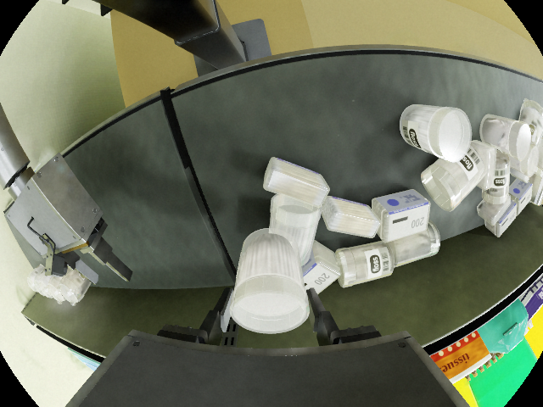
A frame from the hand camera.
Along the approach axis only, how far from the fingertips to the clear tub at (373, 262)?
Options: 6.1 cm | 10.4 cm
10.4 cm
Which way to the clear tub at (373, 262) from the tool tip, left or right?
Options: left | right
right
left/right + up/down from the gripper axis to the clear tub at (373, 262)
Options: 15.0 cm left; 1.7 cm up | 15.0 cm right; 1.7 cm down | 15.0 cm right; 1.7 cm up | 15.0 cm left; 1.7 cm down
15.0 cm right; 1.7 cm down
